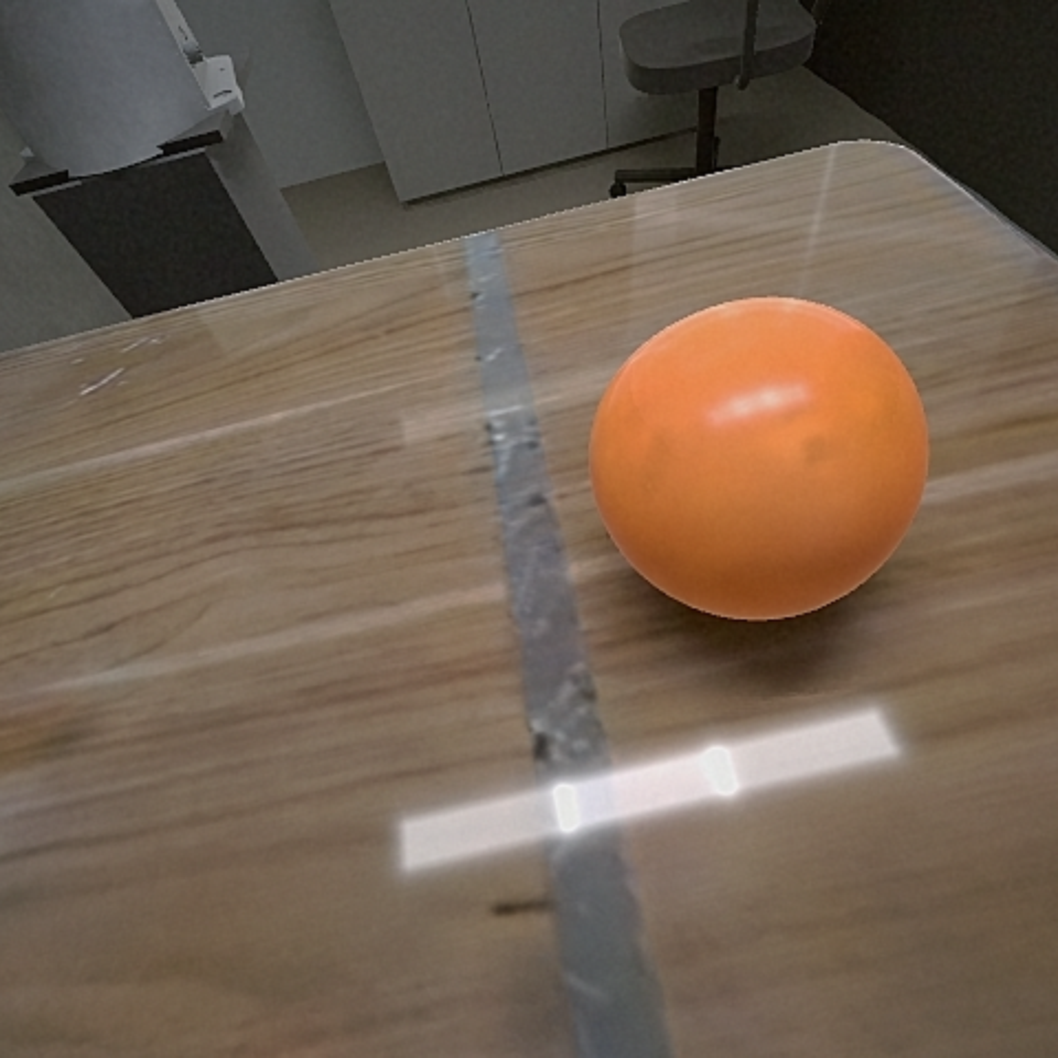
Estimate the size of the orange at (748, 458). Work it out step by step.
Physical size ≈ 6.9 cm
Endpoints: (588, 458), (927, 458)
Size in the image = 927 - 588 = 339 px
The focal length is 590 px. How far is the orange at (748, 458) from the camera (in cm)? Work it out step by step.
Depth = focal length · physical size / size in the image = 590 · 6.9 / 339 = 12.0 cm
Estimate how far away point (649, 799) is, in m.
0.141
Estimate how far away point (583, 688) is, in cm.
15.9
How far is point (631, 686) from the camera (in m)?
0.157
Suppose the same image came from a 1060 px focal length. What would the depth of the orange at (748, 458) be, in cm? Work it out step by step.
Depth = focal length · physical size / size in the image = 1060 · 6.9 / 339 = 21.6 cm
